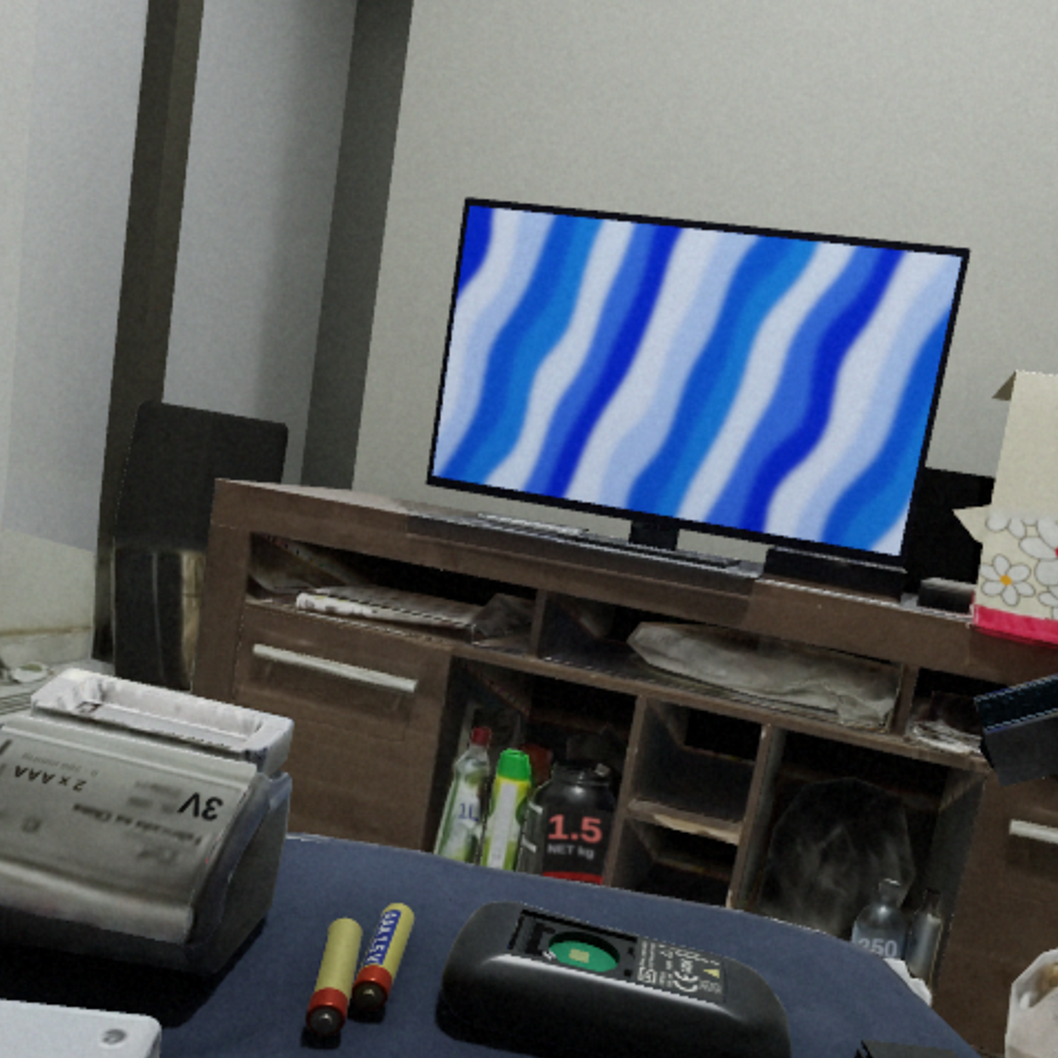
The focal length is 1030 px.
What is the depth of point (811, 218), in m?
1.782
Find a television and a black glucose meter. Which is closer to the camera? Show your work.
Television: at (762, 432), depth ~ 146.1 cm
Black glucose meter: at (612, 990), depth ~ 27.2 cm
Compare the depths: 27.2 < 146.1
Closer: black glucose meter
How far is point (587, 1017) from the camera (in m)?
0.269
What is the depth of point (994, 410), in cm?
174.2
